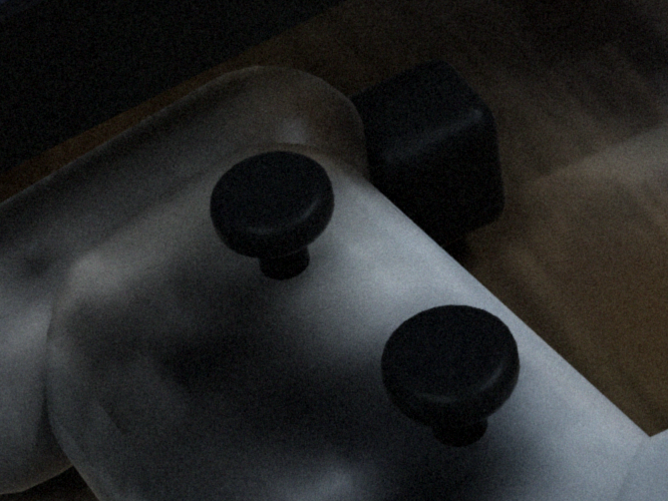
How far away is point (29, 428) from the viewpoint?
1.099ft

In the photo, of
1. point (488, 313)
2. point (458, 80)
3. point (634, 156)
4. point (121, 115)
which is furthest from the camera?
point (121, 115)

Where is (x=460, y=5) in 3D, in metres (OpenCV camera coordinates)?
(0.024, -0.046, 0.428)

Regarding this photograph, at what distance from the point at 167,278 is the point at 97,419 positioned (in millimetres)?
23

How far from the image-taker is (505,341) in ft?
0.933

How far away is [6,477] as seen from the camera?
1.118 ft

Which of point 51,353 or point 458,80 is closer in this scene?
point 51,353

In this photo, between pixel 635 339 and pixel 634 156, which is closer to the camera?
pixel 635 339

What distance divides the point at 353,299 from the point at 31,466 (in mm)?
59

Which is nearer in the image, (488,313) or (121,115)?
(488,313)

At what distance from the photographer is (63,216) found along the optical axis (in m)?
0.340

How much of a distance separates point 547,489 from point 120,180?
9.3cm

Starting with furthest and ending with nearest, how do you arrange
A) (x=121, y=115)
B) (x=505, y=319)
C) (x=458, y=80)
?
(x=121, y=115) > (x=458, y=80) > (x=505, y=319)

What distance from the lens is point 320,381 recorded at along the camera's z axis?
1.003 ft

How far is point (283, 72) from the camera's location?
0.358 m

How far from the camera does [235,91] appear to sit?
353mm

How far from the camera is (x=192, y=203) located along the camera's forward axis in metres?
0.338

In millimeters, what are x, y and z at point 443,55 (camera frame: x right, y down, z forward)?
(20, -36, 418)

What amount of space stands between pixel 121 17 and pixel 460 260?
80 millimetres

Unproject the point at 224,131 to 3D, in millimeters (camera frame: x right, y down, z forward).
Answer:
(-17, -18, 347)

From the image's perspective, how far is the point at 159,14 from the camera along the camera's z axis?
32.9cm

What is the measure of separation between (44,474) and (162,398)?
0.041 m

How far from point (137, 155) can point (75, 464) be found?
0.048 m
